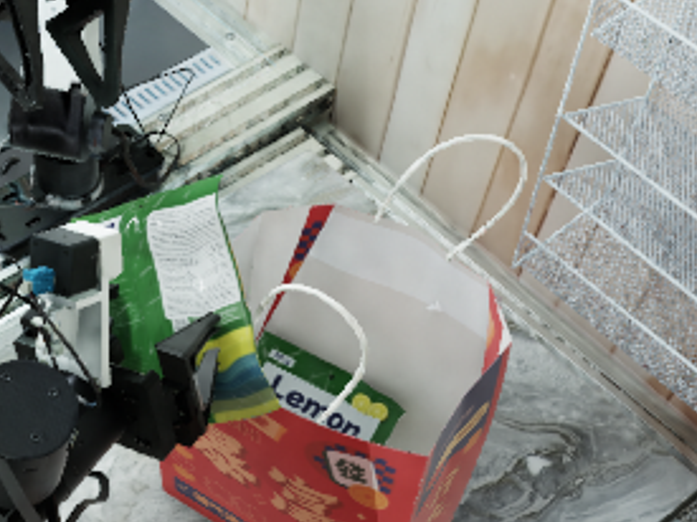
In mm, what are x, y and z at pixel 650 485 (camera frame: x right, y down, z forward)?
(253, 192, 1152)

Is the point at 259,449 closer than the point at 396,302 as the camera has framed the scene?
Yes

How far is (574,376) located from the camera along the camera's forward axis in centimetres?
121.7

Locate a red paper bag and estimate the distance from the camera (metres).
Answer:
[282, 462], 0.893 metres

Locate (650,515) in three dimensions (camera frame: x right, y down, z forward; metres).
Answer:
(0.249, 0.214, 1.133)

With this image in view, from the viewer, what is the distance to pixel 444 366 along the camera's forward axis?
98.8cm

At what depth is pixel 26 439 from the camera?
63.1 centimetres

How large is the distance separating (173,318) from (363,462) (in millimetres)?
154

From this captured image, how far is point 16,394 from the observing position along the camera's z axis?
64.4 centimetres

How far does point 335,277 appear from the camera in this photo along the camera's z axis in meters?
0.978

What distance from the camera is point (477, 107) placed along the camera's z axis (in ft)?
4.203

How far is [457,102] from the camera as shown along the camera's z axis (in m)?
1.298

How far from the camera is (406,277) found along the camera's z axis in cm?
96.8

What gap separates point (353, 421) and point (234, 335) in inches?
9.32

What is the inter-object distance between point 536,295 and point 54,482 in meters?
0.753

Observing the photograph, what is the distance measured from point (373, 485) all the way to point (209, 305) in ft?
0.551
